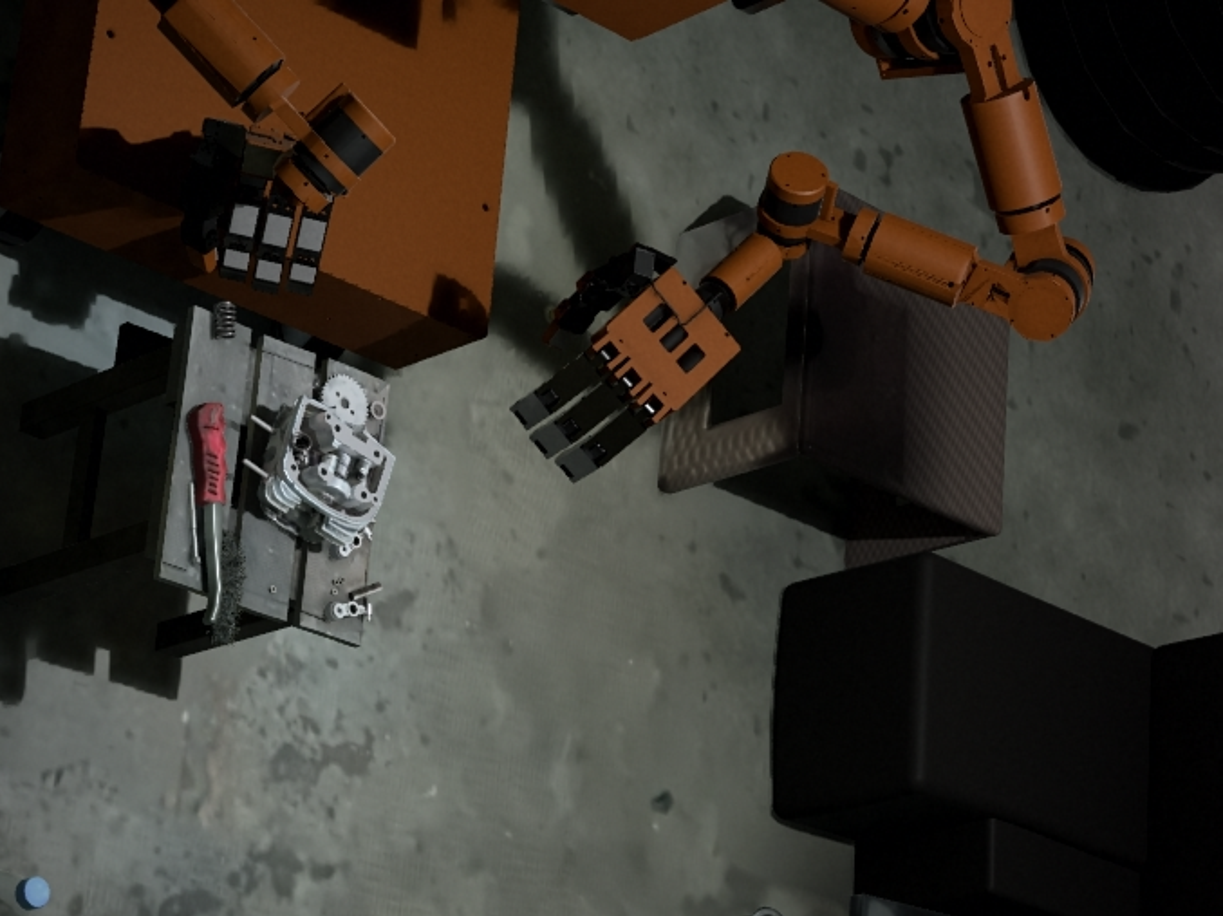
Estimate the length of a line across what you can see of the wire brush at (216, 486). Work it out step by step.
True span ~ 25.3 cm
Edge pixels: (210, 403), (228, 642)
Span in pixels = sqrt((228 - 210)**2 + (642 - 403)**2) = 240 px
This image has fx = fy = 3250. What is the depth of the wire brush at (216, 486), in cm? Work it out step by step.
Depth = focal length * true span / span in pixels = 3250 * 25.3 / 240 = 342.6 cm
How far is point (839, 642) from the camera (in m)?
4.347
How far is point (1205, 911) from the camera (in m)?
4.362
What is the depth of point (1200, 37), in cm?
484.9
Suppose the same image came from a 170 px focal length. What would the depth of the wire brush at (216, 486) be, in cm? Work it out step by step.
Depth = focal length * true span / span in pixels = 170 * 25.3 / 240 = 17.9 cm
